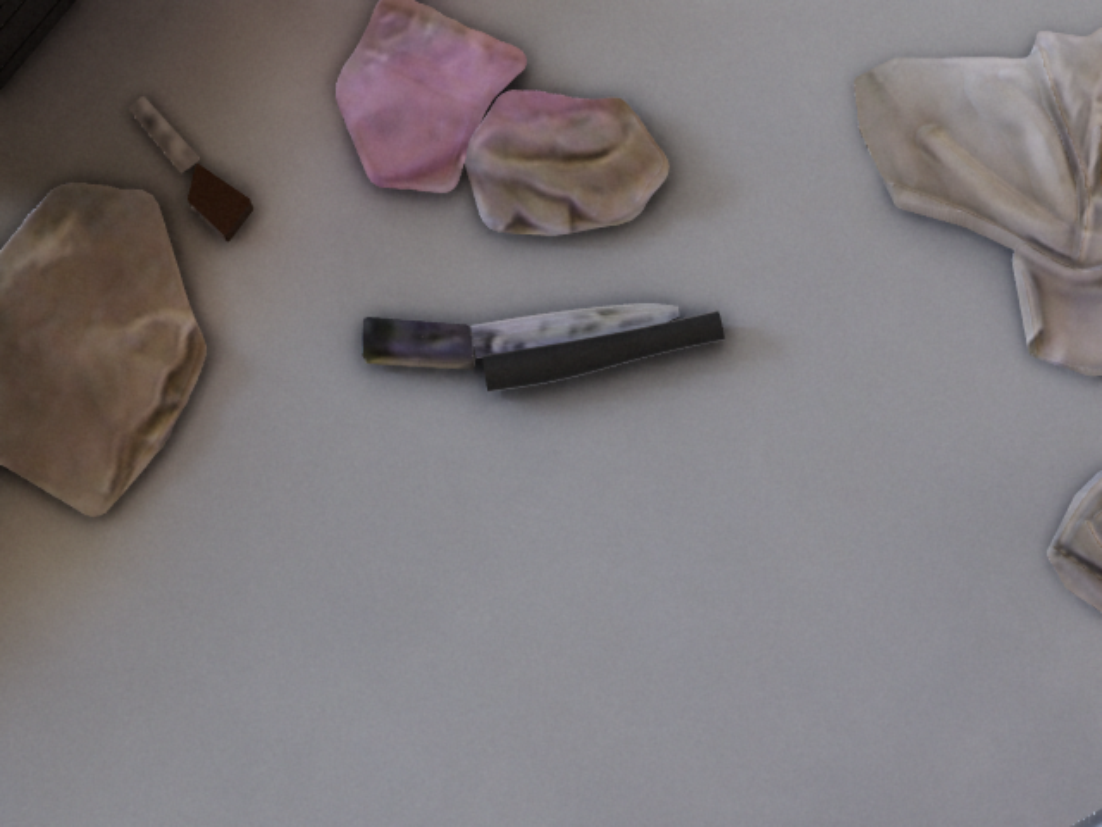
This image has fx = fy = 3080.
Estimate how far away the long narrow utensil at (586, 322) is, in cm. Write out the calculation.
Physical size: about 11.9 cm
Edge pixels: (473, 341), (669, 309)
Size in the image = sqrt((669 - 473)^2 + (341 - 309)^2) = 199 px
Depth = focal length * physical size / size in the image = 3080 * 11.9 / 199 = 184.2 cm
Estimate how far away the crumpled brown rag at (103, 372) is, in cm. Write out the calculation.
Physical size: about 20.7 cm
Edge pixels: (103, 186), (103, 515)
Size in the image = 515 - 186 = 329 px
Depth = focal length * physical size / size in the image = 3080 * 20.7 / 329 = 193.8 cm
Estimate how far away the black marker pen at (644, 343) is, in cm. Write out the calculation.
Physical size: about 12.3 cm
Edge pixels: (520, 368), (722, 329)
Size in the image = sqrt((722 - 520)^2 + (368 - 329)^2) = 206 px
Depth = focal length * physical size / size in the image = 3080 * 12.3 / 206 = 183.9 cm
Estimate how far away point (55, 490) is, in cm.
184.0
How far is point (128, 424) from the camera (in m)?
1.845
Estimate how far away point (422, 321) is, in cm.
185.2
